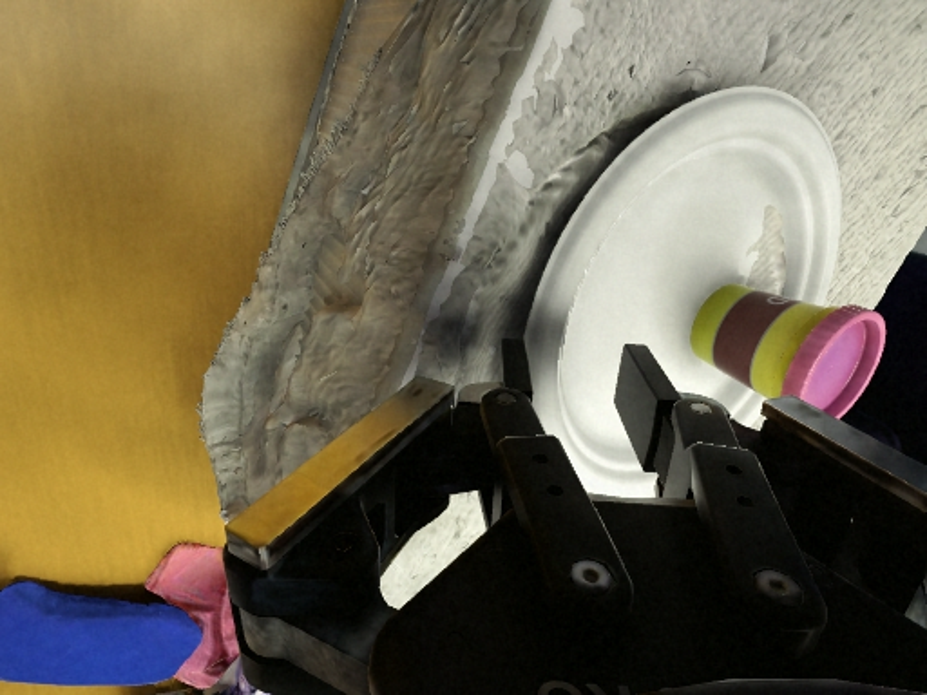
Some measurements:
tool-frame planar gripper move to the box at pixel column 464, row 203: Left 34 millimetres and up 51 millimetres
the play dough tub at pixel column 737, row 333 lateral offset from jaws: Right 75 millimetres
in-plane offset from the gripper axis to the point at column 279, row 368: Left 123 millimetres and down 34 millimetres
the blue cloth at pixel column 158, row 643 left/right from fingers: Left 226 millimetres
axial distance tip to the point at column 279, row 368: 66 millimetres
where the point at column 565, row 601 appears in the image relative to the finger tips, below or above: Below
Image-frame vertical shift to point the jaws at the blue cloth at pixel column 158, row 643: Down
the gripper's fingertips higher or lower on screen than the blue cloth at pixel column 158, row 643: Higher
